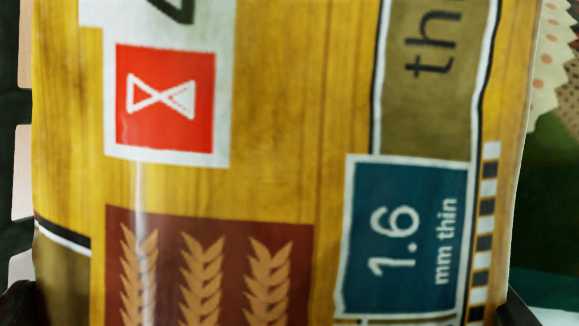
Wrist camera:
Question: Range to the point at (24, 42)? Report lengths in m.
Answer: 0.233

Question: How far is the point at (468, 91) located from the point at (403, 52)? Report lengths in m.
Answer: 0.011

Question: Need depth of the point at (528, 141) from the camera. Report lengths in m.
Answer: 0.113

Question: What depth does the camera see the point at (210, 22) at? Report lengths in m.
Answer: 0.076

